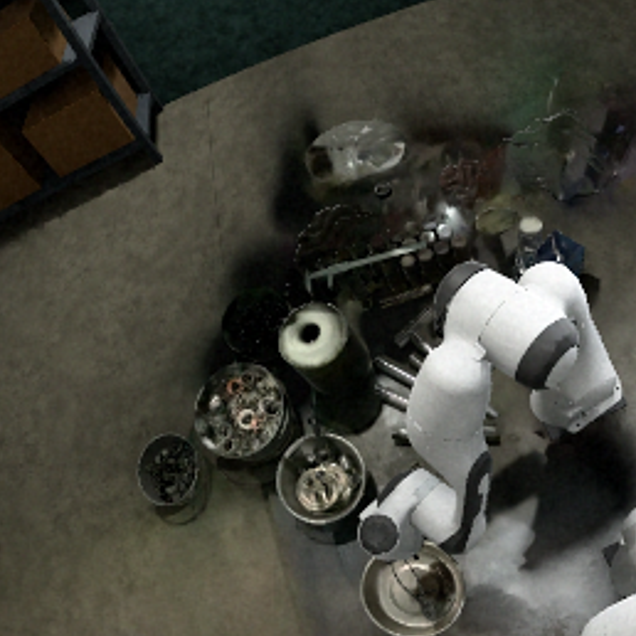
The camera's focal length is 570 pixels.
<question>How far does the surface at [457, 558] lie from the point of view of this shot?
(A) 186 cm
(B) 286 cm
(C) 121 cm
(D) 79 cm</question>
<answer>C</answer>
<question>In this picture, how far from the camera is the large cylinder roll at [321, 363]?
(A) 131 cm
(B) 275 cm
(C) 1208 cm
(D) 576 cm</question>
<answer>A</answer>
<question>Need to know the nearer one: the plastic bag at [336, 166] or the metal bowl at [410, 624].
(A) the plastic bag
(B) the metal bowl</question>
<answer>B</answer>
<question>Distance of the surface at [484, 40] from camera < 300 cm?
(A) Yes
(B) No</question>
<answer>A</answer>
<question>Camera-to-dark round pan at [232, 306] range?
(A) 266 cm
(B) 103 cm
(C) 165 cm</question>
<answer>C</answer>
